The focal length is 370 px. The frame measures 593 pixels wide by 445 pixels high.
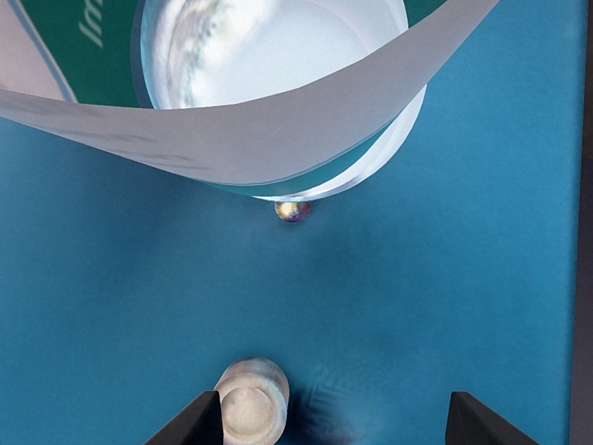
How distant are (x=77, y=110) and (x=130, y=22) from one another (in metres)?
0.079

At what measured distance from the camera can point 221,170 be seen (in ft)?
0.119

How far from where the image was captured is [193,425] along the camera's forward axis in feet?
0.201

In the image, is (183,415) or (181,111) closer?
(181,111)

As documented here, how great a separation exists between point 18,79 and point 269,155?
0.030 metres

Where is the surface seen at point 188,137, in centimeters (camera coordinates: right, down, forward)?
(-0.6, -0.5, 2.2)

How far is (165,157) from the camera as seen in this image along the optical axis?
1.13 inches

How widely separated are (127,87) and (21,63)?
0.113 feet

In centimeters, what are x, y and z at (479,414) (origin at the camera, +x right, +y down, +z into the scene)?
(3.2, 3.3, 6.3)

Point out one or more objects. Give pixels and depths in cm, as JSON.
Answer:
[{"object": "small round plug", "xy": [247, 418], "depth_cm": 10.4}]

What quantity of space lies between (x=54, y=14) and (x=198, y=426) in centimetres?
6.8

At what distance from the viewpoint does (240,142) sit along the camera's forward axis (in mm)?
25

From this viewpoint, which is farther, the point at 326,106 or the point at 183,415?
the point at 183,415

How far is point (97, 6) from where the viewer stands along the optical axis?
0.069 m

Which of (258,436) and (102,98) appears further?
(258,436)

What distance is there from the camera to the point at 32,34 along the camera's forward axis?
1.99 inches

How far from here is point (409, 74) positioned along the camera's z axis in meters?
0.024

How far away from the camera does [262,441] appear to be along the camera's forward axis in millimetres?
101
